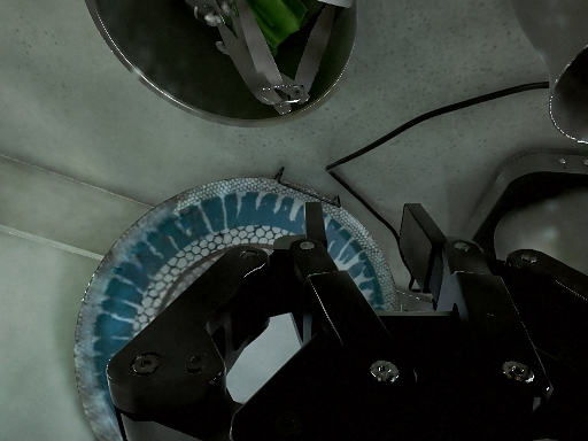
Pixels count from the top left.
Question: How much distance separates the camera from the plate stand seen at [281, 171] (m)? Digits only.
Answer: 0.494

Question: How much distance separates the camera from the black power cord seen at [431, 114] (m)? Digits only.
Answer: 0.358

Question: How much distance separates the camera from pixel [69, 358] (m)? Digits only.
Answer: 0.511

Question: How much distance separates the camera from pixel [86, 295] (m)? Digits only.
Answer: 0.468

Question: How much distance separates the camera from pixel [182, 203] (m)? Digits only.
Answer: 0.495

